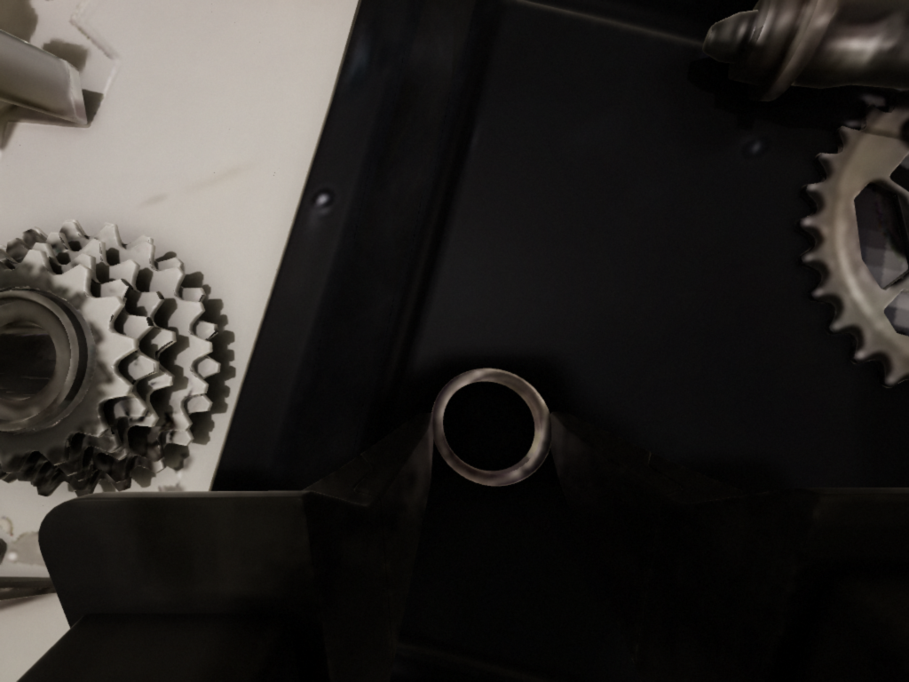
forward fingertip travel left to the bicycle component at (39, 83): 4.3 cm
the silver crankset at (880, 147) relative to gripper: right: 14.2 cm, up: 9.0 cm, forward: 4.1 cm
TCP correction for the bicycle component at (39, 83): left: 15.8 cm, up: 11.1 cm
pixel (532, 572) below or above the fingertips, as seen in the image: below
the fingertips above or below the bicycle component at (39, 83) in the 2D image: below
